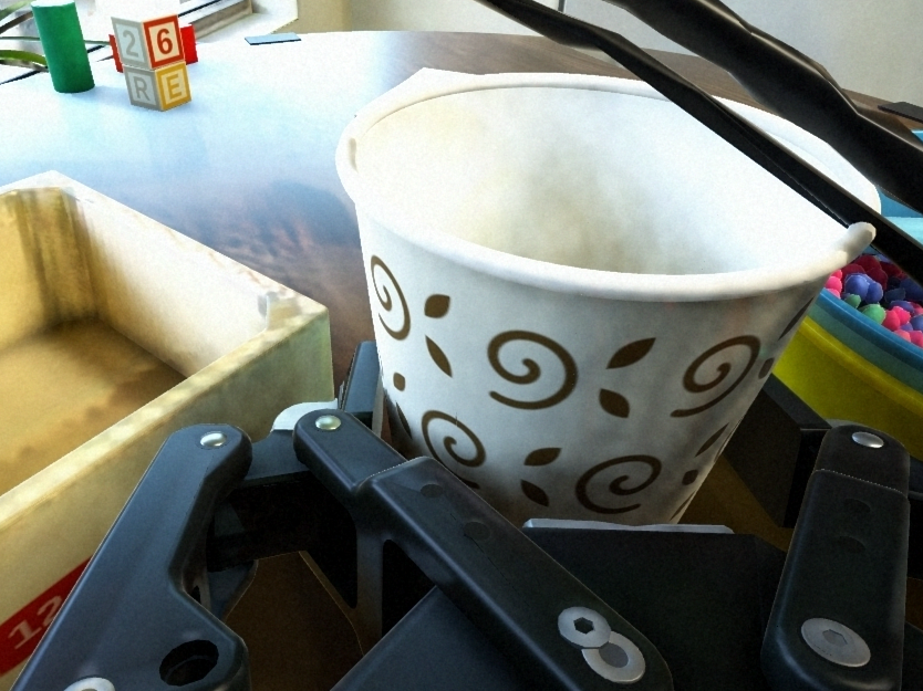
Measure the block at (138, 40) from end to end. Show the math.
Physical size ≈ 4.2 cm
Endpoints: (116, 45), (180, 32)
Size in the image = sqrt((180 - 116)^2 + (45 - 32)^2) = 65 px
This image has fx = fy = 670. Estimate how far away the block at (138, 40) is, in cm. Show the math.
Distance from the camera = focal length * physical size / size in the image = 670 * 4.2 / 65 = 43.3 cm
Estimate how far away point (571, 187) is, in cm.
16.1
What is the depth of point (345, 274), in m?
0.290
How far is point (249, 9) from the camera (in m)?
1.552
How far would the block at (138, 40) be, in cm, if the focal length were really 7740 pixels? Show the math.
Distance from the camera = focal length * physical size / size in the image = 7740 * 4.2 / 65 = 500.1 cm
